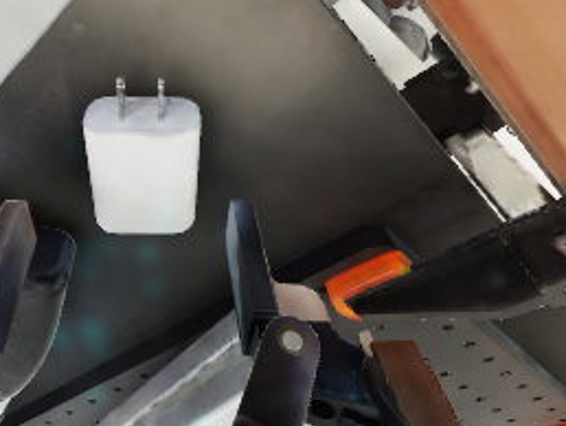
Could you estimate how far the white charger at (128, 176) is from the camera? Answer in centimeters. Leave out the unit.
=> 13.3
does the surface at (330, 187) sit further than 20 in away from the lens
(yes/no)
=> No.
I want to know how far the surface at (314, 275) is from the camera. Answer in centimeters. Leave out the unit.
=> 21.6
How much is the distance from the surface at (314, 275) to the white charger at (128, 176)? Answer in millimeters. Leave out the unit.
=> 110
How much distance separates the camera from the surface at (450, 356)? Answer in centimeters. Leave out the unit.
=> 29.9
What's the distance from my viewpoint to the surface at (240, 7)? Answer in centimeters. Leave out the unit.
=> 12.3
